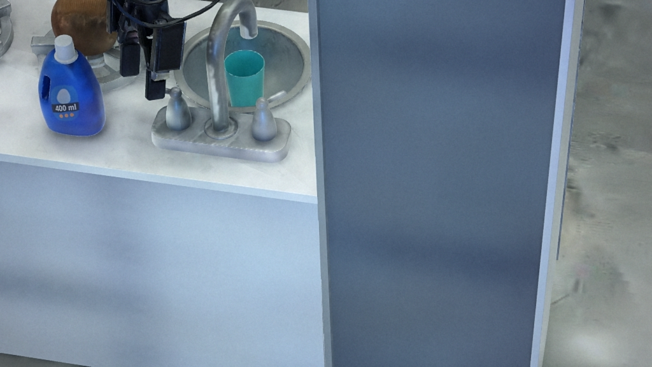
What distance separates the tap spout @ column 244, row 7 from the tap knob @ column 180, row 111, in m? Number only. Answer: 0.14
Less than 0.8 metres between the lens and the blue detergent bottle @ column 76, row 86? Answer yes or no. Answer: No
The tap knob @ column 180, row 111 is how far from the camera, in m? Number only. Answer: 1.83
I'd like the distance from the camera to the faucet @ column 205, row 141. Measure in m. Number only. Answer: 1.84
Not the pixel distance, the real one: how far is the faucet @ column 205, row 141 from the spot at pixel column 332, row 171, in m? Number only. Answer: 0.15
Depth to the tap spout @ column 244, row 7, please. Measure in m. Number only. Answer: 1.79
